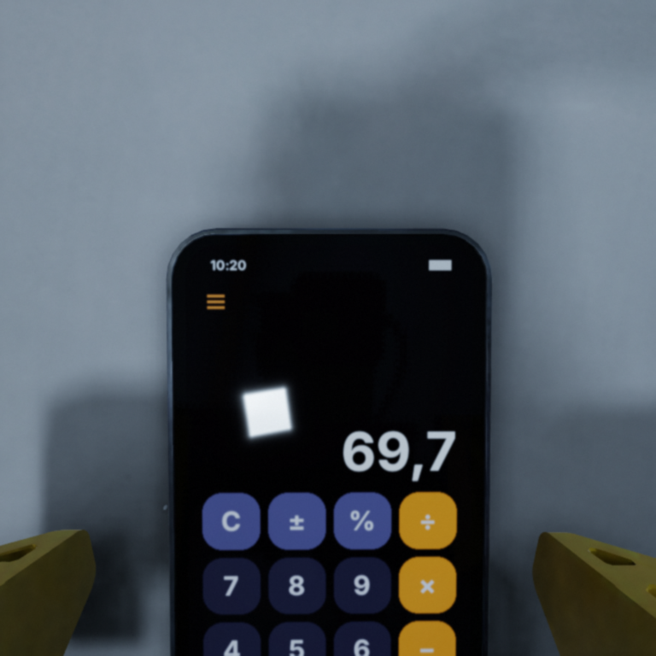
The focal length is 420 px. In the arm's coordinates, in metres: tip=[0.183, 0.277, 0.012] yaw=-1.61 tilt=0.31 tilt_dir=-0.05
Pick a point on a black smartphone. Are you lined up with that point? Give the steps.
Black smartphone: at (345, 471)
Spot straight below the gripper: (312, 529)
Error right in the image ≈ 0.007 m
Error up in the image ≈ 0.014 m
Image right, in the arm's axes = (cos(yaw), sin(yaw)) = (cos(-1.61), sin(-1.61)) = (-0.039, -0.999)
Image up, in the arm's axes = (-sin(yaw), cos(yaw)) = (0.999, -0.039)
Move = error right * image right + error up * image up = 0.007 * (-0.039, -0.999) + 0.014 * (0.999, -0.039) = (0.014, -0.008) m
Goal = tip + move = (0.183, 0.277) + (0.014, -0.008) = (0.197, 0.269) m
Length of the move = sqrt(0.014^2 + (-0.008)^2) = 0.016 m
Lined up (within 0.02 m)? 0.016 < 0.02, so yes
